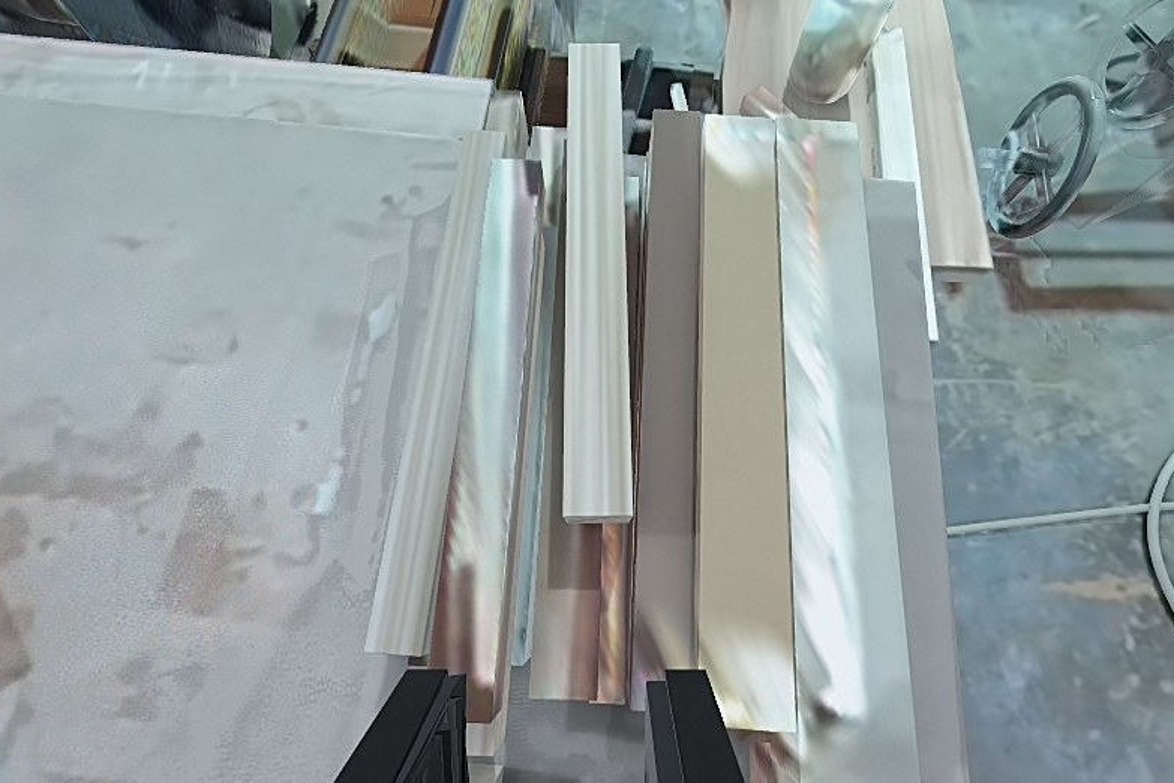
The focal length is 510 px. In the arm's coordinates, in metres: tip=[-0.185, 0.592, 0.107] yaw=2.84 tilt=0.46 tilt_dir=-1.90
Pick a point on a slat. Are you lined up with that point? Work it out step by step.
Slat: pixel (498, 461)
Going straight down, the gripper lands at: (577, 665)
Error right in the picture ~ -0.026 m
Error up in the picture ~ 0.064 m
Picture right, in the arm's axes = (cos(yaw), sin(yaw)) = (cos(2.84), sin(2.84)) = (-0.955, 0.297)
Picture up, in the arm's axes = (-sin(yaw), cos(yaw)) = (-0.297, -0.955)
Move = error right * picture right + error up * picture up = -0.026 * (-0.955, 0.297) + 0.064 * (-0.297, -0.955) = (0.006, -0.069) m
Goal = tip + move = (-0.185, 0.592) + (0.006, -0.069) = (-0.179, 0.523) m
Length of the move = sqrt(0.006**2 + (-0.069)**2) = 0.069 m
Lined up (within 0.02 m)? 0.069 >= 0.02, so no
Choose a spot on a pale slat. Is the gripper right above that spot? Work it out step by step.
Pale slat: pixel (598, 363)
Going straight down, the gripper lands at: (577, 665)
Error right in the picture ~ 0.006 m
Error up in the picture ~ 0.097 m
Picture right, in the arm's axes = (cos(yaw), sin(yaw)) = (cos(2.84), sin(2.84)) = (-0.955, 0.297)
Picture up, in the arm's axes = (-sin(yaw), cos(yaw)) = (-0.297, -0.955)
Move = error right * picture right + error up * picture up = 0.006 * (-0.955, 0.297) + 0.097 * (-0.297, -0.955) = (-0.035, -0.091) m
Goal = tip + move = (-0.185, 0.592) + (-0.035, -0.091) = (-0.220, 0.501) m
Length of the move = sqrt((-0.035)**2 + (-0.091)**2) = 0.097 m
Lined up (within 0.02 m)? 0.097 >= 0.02, so no
